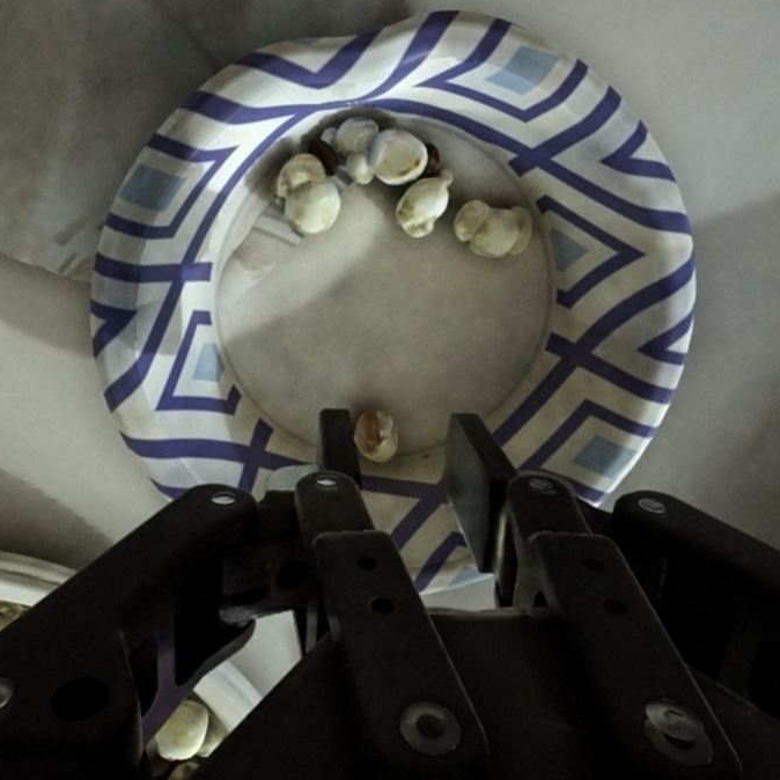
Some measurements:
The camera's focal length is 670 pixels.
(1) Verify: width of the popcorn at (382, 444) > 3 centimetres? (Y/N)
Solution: N
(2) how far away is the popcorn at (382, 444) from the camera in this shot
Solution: Depth: 196 millimetres.
